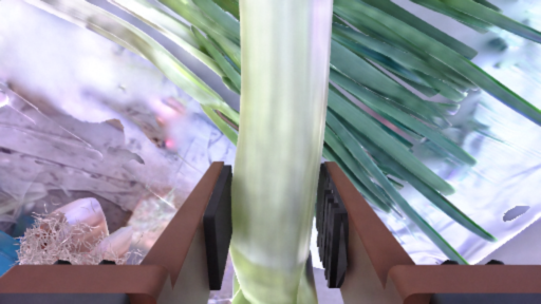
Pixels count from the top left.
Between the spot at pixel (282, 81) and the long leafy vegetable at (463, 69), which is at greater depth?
My answer is the long leafy vegetable at (463, 69).
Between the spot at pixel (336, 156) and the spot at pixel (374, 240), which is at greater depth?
My answer is the spot at pixel (336, 156).
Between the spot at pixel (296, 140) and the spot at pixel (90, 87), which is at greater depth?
My answer is the spot at pixel (90, 87).
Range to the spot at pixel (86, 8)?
Looks like 335 millimeters.
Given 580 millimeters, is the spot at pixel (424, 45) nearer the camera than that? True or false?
True.
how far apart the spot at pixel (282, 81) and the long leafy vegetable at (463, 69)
Estimated: 308 millimeters.
